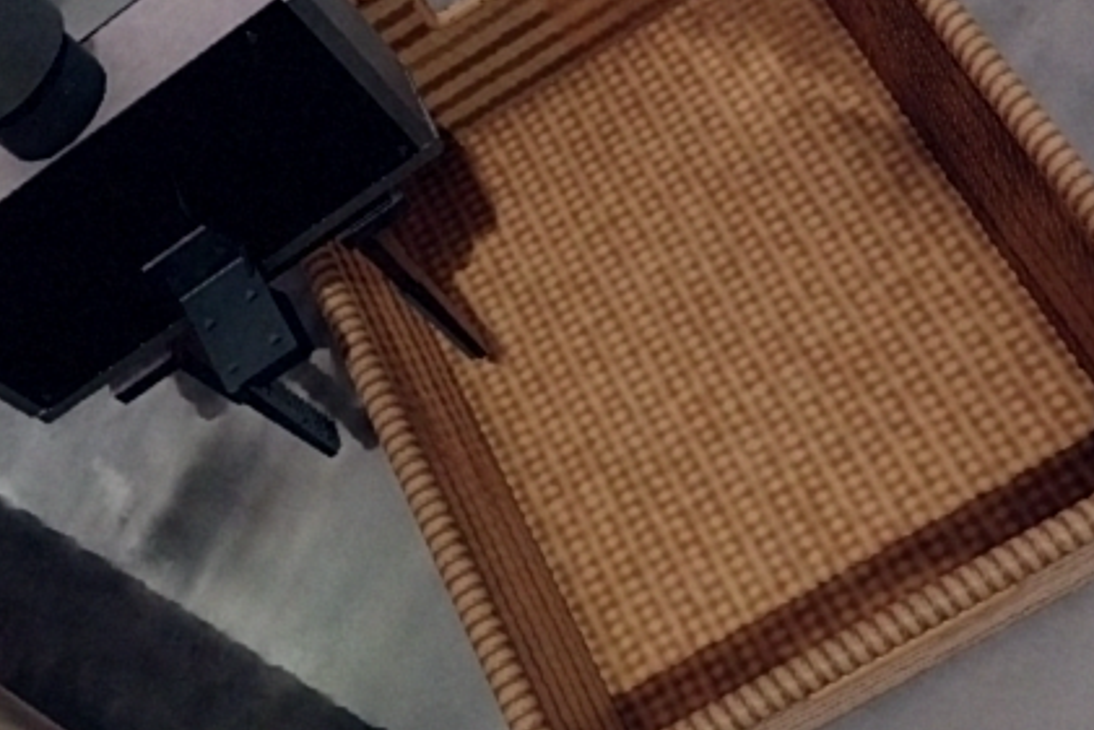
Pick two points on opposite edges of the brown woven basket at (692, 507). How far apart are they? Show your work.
Real span ~ 24.8 cm
Edge pixels: (398, 481), (1026, 87)
Apparent span = sqrt((1026 - 398)**2 + (481 - 87)**2) = 741 px
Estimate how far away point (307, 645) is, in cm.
63.9
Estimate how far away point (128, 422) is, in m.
0.706
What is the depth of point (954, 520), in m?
0.565
